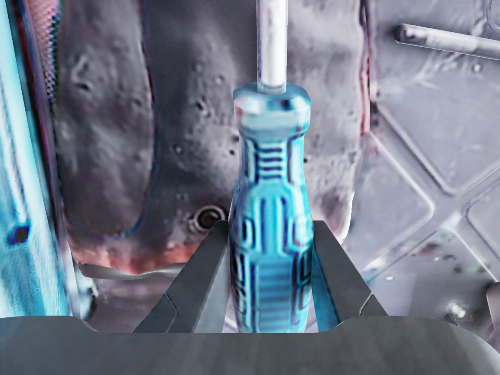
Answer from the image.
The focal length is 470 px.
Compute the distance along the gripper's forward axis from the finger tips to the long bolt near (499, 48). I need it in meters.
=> 0.049 metres
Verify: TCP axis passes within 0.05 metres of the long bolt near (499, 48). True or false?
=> False
